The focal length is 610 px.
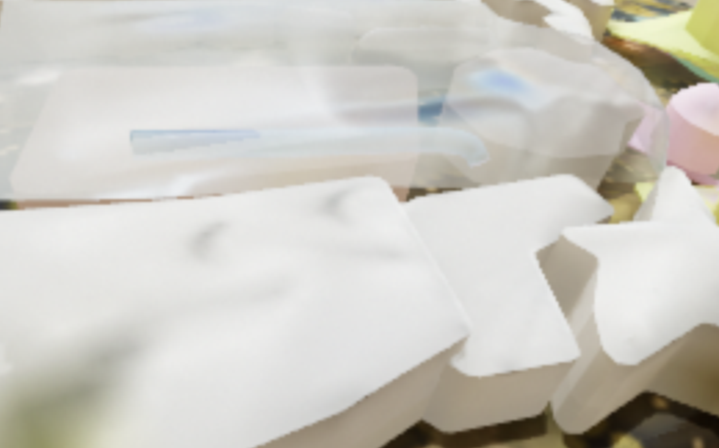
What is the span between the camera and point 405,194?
175 mm

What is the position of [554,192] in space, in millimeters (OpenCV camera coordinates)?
(46, -5, 158)

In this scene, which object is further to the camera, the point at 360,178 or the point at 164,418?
the point at 360,178

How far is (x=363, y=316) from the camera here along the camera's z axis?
0.333ft

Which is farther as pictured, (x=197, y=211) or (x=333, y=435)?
(x=197, y=211)

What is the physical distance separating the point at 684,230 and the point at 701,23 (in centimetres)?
17.0

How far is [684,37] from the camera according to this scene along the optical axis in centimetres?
28.2

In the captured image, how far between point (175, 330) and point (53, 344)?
0.017 metres

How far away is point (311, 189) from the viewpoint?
0.134m

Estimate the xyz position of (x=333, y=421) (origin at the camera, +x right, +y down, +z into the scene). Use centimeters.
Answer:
(-0.5, 3.1, 8.8)

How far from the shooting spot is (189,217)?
0.116 metres

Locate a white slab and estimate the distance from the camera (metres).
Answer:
(206,313), 0.093 metres

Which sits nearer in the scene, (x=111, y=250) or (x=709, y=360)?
(x=111, y=250)

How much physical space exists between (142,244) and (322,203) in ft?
0.126

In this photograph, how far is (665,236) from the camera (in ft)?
0.444

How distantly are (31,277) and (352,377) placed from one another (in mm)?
54

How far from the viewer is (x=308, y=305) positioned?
0.100m

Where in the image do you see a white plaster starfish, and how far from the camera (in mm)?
[604, 308], 119 mm

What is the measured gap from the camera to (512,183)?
0.162 metres
